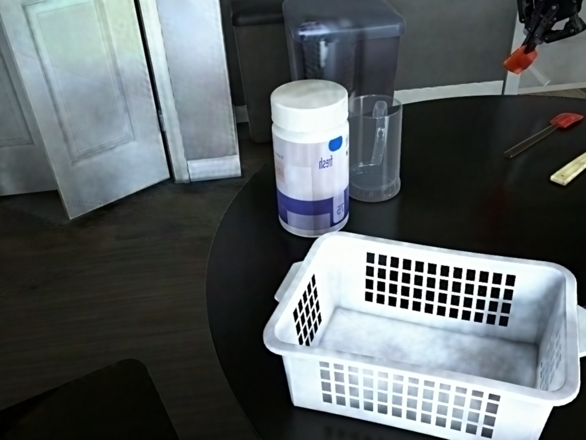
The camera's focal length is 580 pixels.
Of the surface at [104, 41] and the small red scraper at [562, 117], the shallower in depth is the small red scraper at [562, 117].
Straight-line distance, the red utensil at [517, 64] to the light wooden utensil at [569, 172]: 0.21 m.
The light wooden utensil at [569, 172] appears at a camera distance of 0.96 m.
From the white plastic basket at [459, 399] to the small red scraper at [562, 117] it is 0.73 m.
